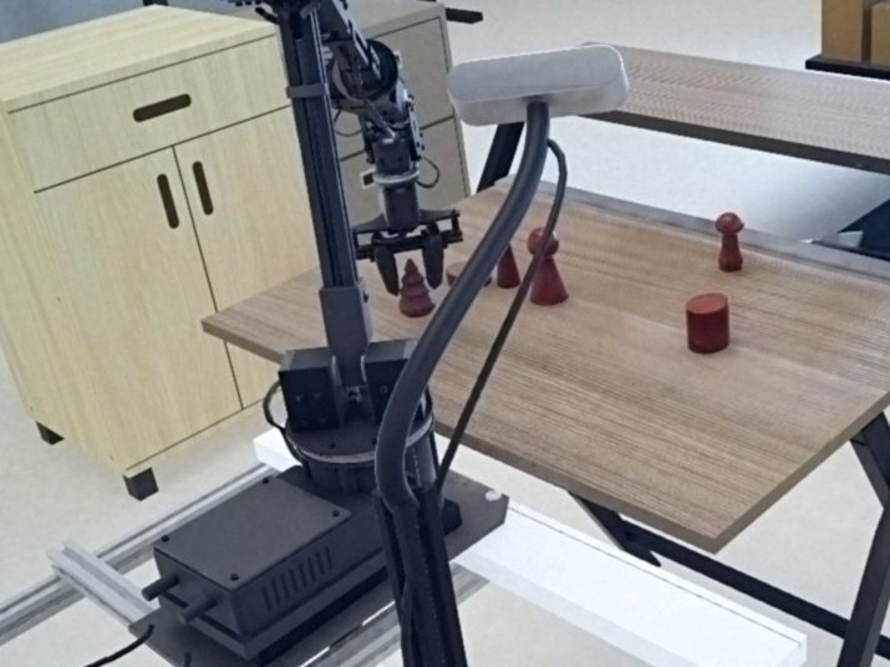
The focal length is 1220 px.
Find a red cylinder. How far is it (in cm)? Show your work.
Pixel: (698, 309)
Edge pixels: (706, 293), (709, 353)
Apparent size = √((709 - 706)² + (353 - 293)²) = 60 px
True size ≈ 5.3 cm
Distance = focal length · true size / apparent size = 1220 · 5.3 / 60 = 107.8 cm
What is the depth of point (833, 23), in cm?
255.7
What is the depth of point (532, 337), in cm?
111.3
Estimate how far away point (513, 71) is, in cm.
60.7
